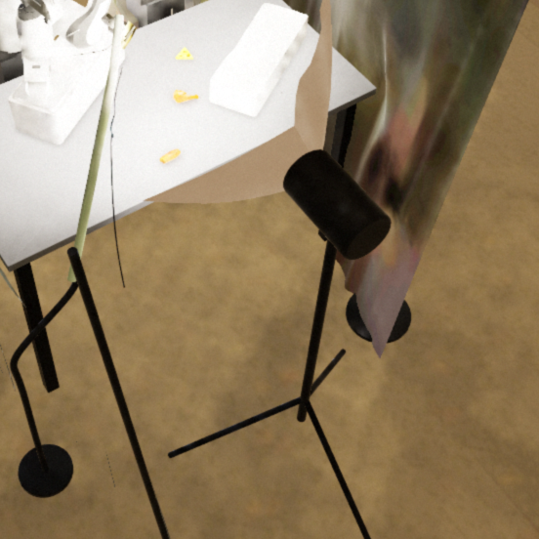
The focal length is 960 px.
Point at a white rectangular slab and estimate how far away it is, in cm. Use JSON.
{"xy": [244, 83], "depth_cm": 270.6}
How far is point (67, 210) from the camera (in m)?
2.50
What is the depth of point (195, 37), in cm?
294.3
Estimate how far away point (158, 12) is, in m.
3.08
